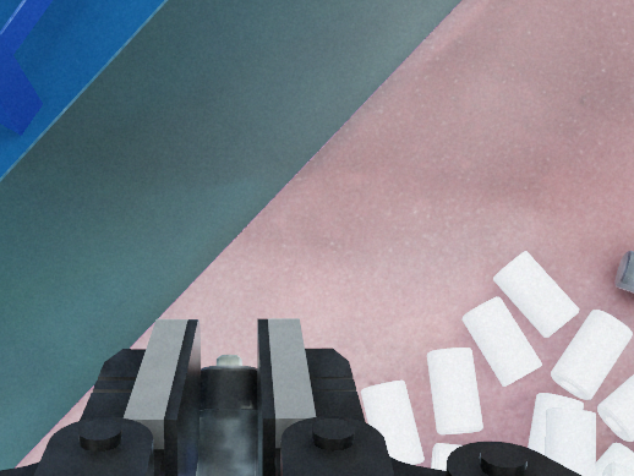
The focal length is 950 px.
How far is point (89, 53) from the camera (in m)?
1.183
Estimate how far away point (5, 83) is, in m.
1.076
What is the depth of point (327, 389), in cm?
13.3
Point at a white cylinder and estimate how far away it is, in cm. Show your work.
Pixel: (453, 371)
Opposite edges: (449, 348), (460, 432)
Apparent span = √((460 − 449)² + (432 − 348)²) = 85 px
Real span ≈ 2.5 cm
Depth = focal length × real span / apparent span = 950 × 2.5 / 85 = 27.9 cm
